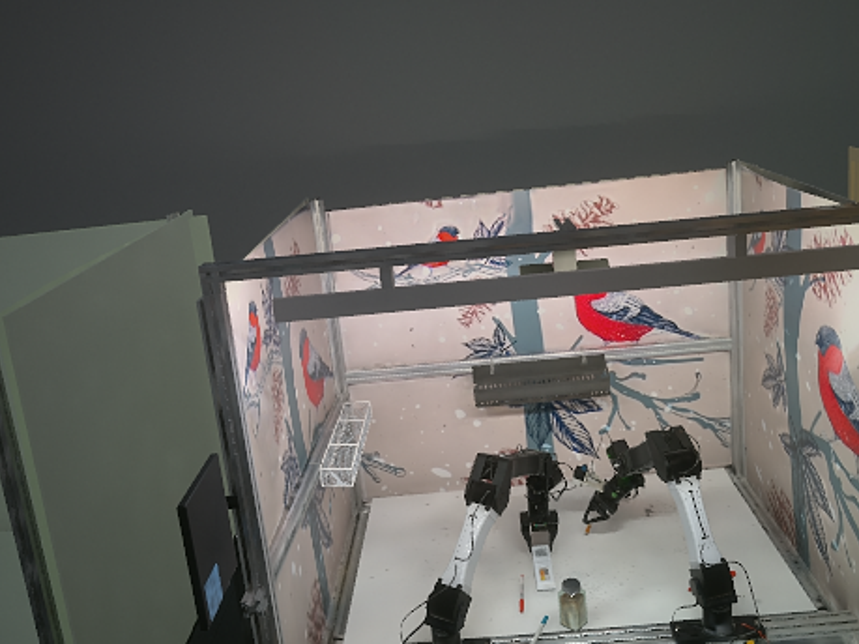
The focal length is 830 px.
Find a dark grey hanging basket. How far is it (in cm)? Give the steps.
Location: (495, 377)
Edges: (473, 383), (608, 371)
Size in pixels = √((608 - 473)² + (383 - 371)²) = 136 px
Physical size ≈ 40.6 cm
Depth = focal length · physical size / size in pixels = 830 · 40.6 / 136 = 247.8 cm
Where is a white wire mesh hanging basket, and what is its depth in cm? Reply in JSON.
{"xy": [363, 433], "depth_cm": 227.5}
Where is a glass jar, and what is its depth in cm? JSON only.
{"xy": [571, 611], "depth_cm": 189.3}
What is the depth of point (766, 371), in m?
2.25
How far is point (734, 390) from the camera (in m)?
2.53
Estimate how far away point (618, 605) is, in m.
1.98
